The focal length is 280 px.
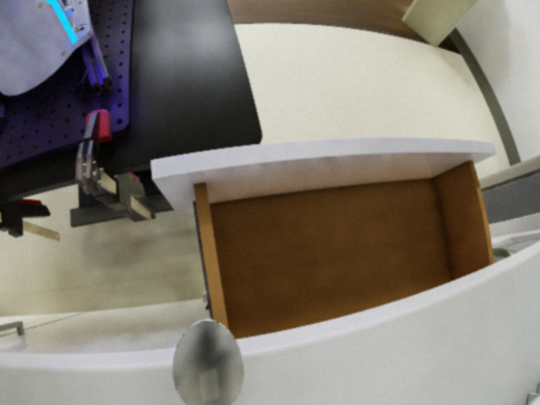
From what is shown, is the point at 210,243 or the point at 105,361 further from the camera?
the point at 210,243

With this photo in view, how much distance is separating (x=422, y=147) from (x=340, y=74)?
1207mm

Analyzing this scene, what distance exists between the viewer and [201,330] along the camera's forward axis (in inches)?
4.59

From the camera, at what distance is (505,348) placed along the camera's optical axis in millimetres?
206

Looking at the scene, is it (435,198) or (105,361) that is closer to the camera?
(105,361)

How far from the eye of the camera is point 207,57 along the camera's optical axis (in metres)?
0.349

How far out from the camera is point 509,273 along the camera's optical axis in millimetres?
225

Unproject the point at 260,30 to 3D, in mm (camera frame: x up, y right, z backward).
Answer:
(924, -16, -1304)

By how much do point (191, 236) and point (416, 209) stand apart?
798 millimetres

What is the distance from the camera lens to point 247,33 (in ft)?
4.212

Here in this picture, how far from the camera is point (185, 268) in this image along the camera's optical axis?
95.8 centimetres

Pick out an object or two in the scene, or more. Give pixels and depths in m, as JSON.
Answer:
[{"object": "spoon", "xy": [197, 350], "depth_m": 0.116}]

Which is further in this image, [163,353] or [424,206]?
[424,206]

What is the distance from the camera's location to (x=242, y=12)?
132.8 centimetres

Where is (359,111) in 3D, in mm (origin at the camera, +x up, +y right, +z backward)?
(445, 445, -1271)

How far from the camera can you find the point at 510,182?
84.5 cm

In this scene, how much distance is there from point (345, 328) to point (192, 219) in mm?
894

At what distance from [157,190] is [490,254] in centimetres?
92.9
